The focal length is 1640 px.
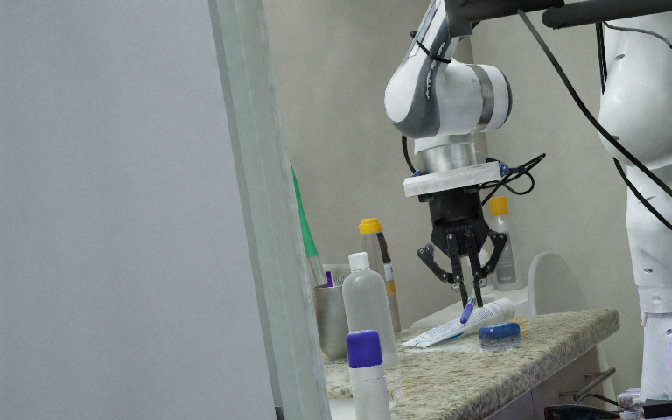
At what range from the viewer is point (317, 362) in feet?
4.76

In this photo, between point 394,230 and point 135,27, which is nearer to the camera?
point 135,27

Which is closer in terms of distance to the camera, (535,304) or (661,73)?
(661,73)

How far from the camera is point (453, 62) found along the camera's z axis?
2.32 m

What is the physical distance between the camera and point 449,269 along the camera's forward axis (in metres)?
3.50

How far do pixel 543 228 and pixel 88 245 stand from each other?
2692 mm

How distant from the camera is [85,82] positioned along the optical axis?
1.18 metres

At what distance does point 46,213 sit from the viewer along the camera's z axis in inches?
45.38

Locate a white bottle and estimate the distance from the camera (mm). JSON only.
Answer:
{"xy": [367, 404], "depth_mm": 1703}

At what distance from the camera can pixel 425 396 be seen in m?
1.98

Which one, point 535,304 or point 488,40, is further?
point 488,40

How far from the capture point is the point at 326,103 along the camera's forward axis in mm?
3041

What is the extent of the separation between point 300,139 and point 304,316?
149.6 centimetres

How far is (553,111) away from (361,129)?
730mm

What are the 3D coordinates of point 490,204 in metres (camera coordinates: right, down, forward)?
(0.332, -0.012, 3.536)

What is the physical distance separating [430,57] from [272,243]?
2.778 feet

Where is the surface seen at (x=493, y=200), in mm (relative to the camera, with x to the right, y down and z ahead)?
(337, -20, 3528)

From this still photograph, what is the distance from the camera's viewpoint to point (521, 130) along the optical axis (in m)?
3.78
